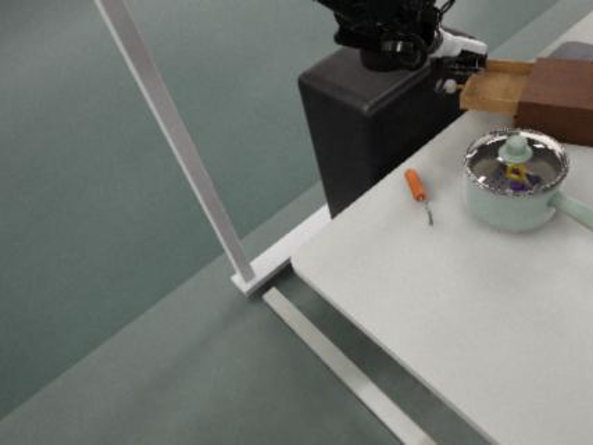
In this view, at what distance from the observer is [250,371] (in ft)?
5.643

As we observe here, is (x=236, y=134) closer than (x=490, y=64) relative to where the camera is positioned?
No

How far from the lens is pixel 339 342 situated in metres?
1.720

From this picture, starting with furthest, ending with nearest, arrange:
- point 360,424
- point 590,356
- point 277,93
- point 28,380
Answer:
point 277,93
point 28,380
point 360,424
point 590,356

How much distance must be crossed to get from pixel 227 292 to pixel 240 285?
122mm

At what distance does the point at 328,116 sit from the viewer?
51.33 inches

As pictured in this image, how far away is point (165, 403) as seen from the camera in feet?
5.610

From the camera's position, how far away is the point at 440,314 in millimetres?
772

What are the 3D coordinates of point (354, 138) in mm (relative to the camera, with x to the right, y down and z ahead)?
(149, -215, 1265)

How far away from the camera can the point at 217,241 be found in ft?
7.121

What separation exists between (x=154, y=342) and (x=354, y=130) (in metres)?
1.172

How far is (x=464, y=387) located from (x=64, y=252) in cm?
212.9

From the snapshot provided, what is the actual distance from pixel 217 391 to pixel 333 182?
2.692ft

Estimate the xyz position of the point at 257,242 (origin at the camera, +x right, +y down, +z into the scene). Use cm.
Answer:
(-16.7, 8.6, 211.3)

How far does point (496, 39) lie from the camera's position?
2.709 m

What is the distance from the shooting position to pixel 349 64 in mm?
1297

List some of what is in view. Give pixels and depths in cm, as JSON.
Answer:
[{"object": "hook", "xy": [417, 191], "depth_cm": 91.8}, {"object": "chest", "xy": [583, 121], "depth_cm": 89.8}, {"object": "green pot", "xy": [504, 219], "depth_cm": 81.7}, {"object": "clear glass pot lid", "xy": [511, 148], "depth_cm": 78.1}]

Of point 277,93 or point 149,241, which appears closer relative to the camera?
point 149,241
